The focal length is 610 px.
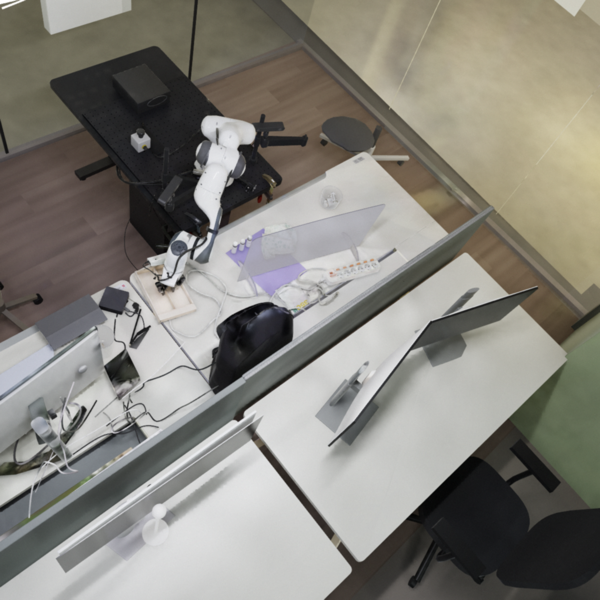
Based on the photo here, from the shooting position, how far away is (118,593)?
2210mm

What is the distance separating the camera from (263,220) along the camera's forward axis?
3.188m

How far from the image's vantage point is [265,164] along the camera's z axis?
3.346m

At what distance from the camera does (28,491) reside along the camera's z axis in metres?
2.407

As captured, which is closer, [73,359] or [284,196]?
[73,359]

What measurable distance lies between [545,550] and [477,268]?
1447mm

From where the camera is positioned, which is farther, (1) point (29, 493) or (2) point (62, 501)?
(1) point (29, 493)

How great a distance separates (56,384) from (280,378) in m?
0.953

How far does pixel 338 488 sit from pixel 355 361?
60.1cm

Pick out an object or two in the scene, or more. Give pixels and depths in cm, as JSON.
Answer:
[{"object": "dark grey box", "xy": [84, 316], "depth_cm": 264.7}, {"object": "divider screen", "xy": [311, 243], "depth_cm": 296.0}, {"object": "small dark computer", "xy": [114, 300], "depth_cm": 273.7}, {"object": "white power strip", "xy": [371, 264], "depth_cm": 317.5}]

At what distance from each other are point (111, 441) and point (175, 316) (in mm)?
601

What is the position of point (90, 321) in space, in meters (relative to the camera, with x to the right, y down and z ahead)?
(-0.906, 0.094, 2.649)

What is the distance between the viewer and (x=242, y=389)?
7.684ft

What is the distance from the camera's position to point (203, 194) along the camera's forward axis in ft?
8.369

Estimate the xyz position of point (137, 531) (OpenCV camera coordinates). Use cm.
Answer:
(-61.4, 87.7, 232.1)

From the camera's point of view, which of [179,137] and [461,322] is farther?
[179,137]

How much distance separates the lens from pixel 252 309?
2420 mm

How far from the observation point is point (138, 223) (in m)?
3.748
